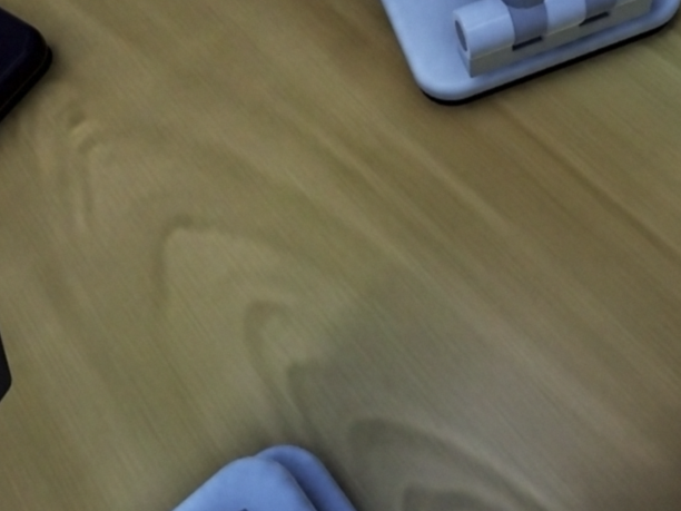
What's the z-distance of pixel (494,241) from the camera? Round it.
Answer:
16 centimetres
Find the distance between pixel (388,440) and the camera. Round it.
Answer:
15 centimetres
Is pixel (66,32) less than 10 centimetres from the camera?
Answer:
nope
Can you measure pixel (106,147) to pixel (494,241)? Round it.
Answer:
10 centimetres
What is the depth value of pixel (607,190)? Round it.
Answer:
16 centimetres
how far away is pixel (66,32) from pixel (168,235)
Round it.
Answer:
7 centimetres
What distance separates pixel (607,190) from pixel (388,440)? Round it.
Answer:
7 centimetres
